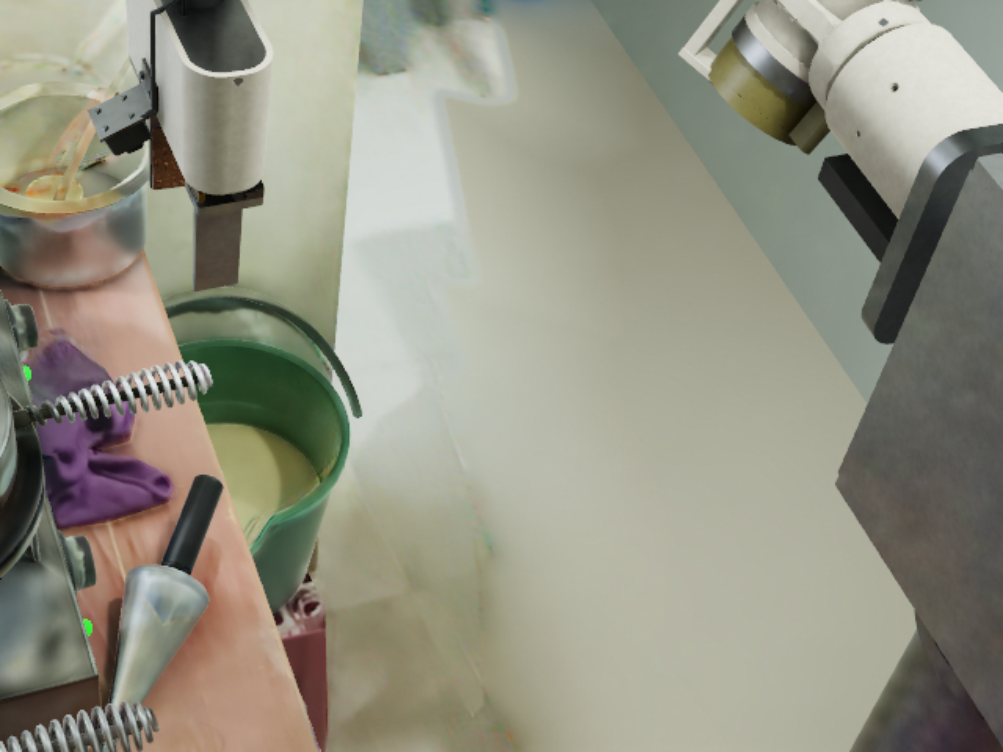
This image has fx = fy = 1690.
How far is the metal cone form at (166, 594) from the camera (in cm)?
128.3
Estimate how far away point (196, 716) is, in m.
1.267
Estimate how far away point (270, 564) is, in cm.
198.0
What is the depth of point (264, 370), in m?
2.076
